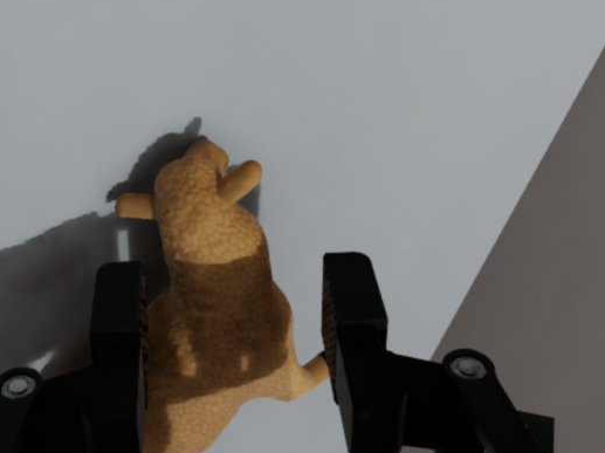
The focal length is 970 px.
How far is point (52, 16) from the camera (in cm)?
15.9
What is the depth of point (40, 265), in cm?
18.5
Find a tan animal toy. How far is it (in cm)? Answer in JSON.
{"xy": [212, 261], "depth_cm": 17.1}
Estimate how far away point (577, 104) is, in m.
0.27
